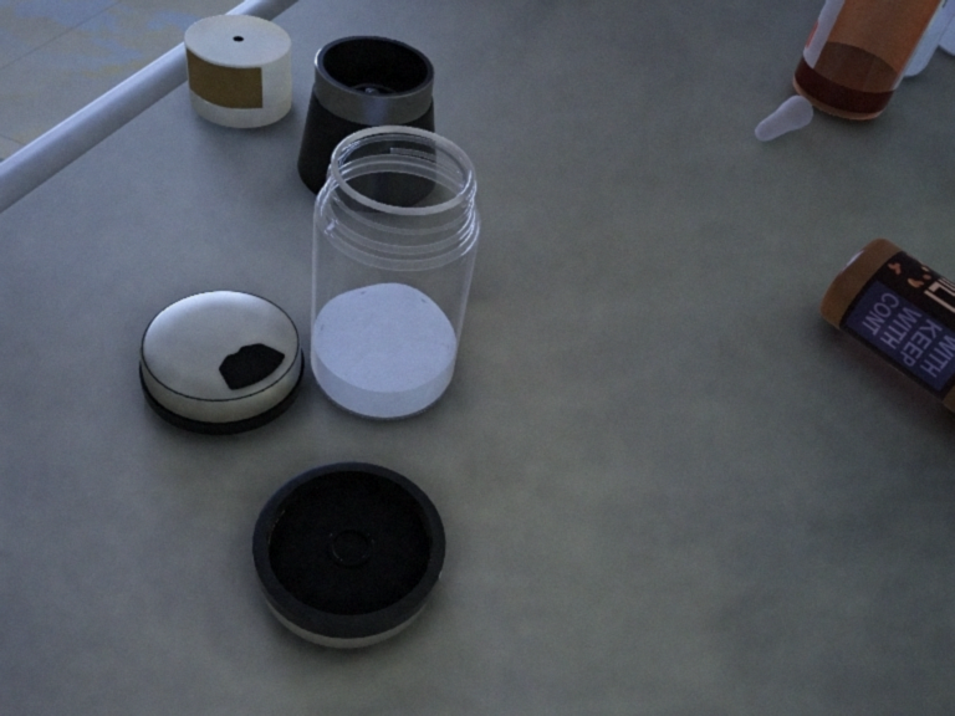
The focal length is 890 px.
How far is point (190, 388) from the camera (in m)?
0.288
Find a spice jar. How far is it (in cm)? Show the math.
Pixel: (922, 301)
Endpoints: (883, 360), (943, 276)
Size in the image = √((943 - 883)² + (360 - 276)²) = 103 px
Physical size ≈ 3.9 cm
Depth = focal length · physical size / size in the image = 890 · 3.9 / 103 = 33.7 cm
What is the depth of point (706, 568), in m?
0.291
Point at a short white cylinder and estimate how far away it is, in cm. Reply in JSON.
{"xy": [236, 82], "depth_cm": 40.1}
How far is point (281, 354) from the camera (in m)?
0.303
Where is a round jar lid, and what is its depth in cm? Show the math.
Pixel: (357, 550)
Endpoints: (252, 555), (444, 555)
Size in the image = 444 - 252 = 192 px
Physical size ≈ 5.5 cm
Depth = focal length · physical size / size in the image = 890 · 5.5 / 192 = 25.5 cm
